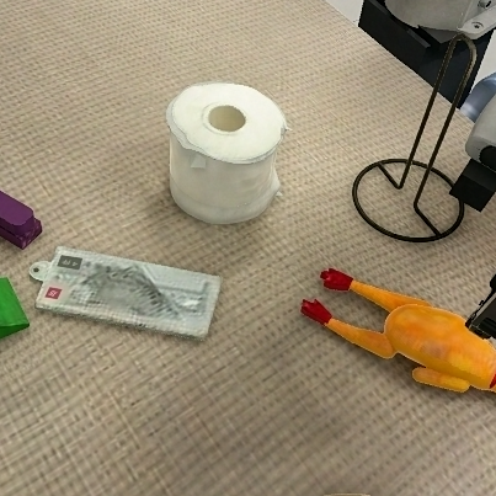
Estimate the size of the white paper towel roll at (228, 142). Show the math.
Physical size ≈ 15.9 cm
Endpoints: (225, 81), (234, 222)
Size in pixels = √((234 - 225)² + (222 - 81)²) = 141 px
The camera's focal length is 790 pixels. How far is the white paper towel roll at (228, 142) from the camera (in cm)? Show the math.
Distance = focal length · physical size / size in pixels = 790 · 15.9 / 141 = 89.1 cm
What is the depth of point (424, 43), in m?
1.119
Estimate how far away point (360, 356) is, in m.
0.773
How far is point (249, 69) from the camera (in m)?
1.061
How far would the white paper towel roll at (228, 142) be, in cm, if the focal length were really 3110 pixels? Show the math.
Distance = focal length · physical size / size in pixels = 3110 · 15.9 / 141 = 350.7 cm
